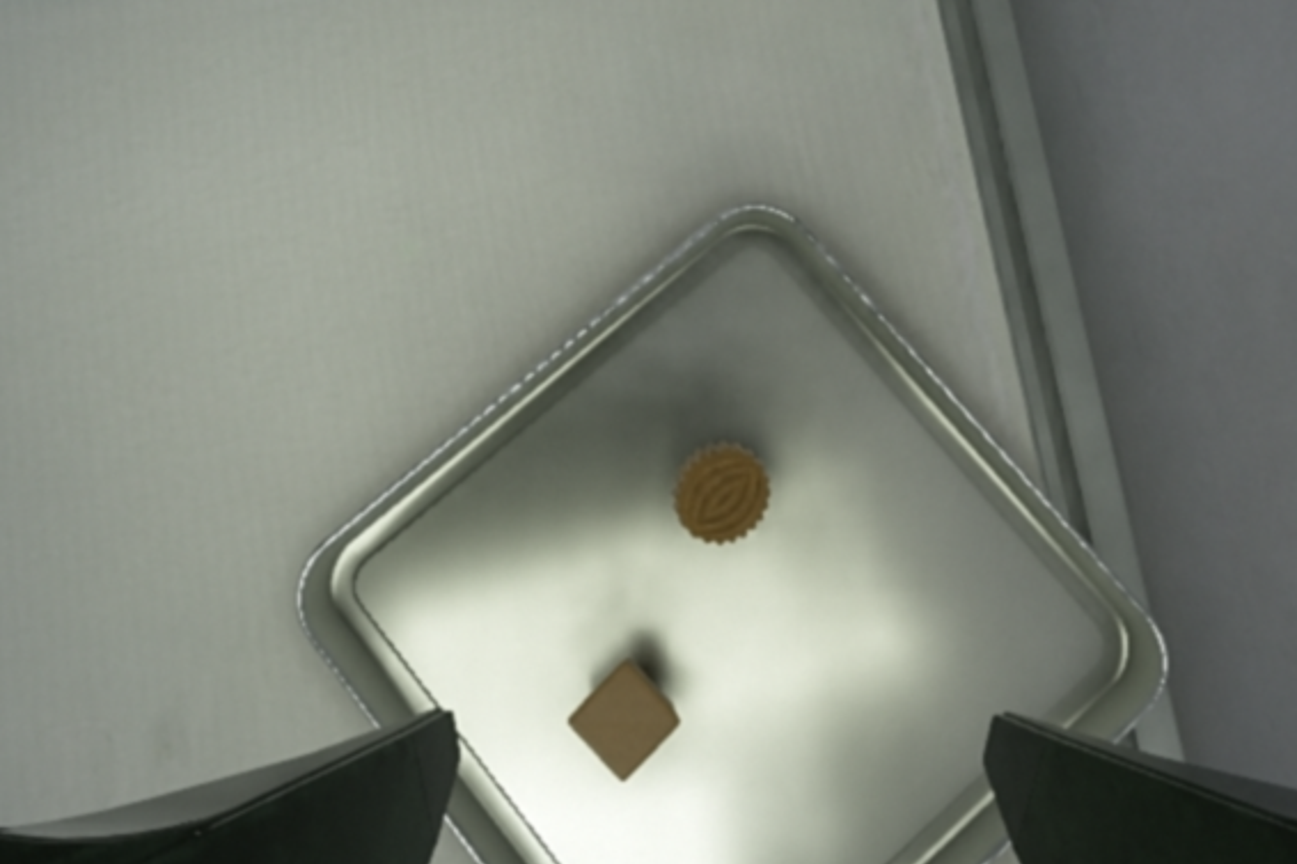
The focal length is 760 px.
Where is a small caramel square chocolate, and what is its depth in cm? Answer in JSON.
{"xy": [622, 718], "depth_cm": 20.2}
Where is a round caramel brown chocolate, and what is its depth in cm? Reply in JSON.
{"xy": [736, 484], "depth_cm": 20.4}
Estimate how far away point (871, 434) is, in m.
0.229
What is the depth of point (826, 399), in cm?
23.0
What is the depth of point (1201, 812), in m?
0.074
